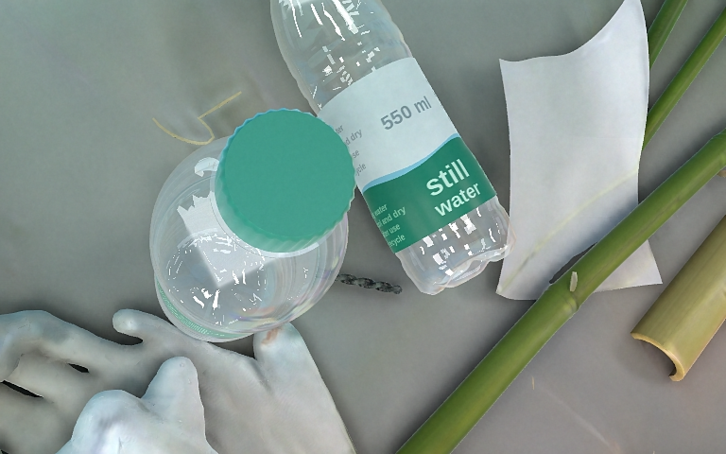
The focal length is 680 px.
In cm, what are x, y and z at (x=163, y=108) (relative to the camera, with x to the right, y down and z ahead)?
(-10.8, -6.4, 36.5)

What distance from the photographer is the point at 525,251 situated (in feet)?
1.293

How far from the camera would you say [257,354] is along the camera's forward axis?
346 mm

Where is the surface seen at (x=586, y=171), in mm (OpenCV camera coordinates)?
(138, -34, 418)

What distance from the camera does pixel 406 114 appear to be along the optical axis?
1.100ft

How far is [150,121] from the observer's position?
362mm

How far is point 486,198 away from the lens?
341mm

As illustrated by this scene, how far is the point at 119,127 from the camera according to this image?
14.04 inches

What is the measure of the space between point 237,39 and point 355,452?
23.6 centimetres

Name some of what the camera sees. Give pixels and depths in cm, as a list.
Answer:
- white paper sheet (571, 156): 41.1 cm
- split bamboo tube (703, 278): 42.2 cm
- green bamboo stick (662, 112): 44.3 cm
- long green bamboo pole (441, 442): 35.0 cm
- clear water bottle (375, 61): 33.6 cm

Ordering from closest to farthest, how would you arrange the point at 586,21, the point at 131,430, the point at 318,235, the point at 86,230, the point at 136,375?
the point at 318,235
the point at 131,430
the point at 136,375
the point at 86,230
the point at 586,21

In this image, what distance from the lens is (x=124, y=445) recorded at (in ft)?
0.937

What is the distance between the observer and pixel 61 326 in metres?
0.316

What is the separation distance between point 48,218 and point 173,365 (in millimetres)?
101

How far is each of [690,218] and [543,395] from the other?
16.1cm

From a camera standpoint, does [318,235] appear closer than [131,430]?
Yes

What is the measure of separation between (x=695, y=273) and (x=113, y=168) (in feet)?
1.155

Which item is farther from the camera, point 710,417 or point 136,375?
point 710,417
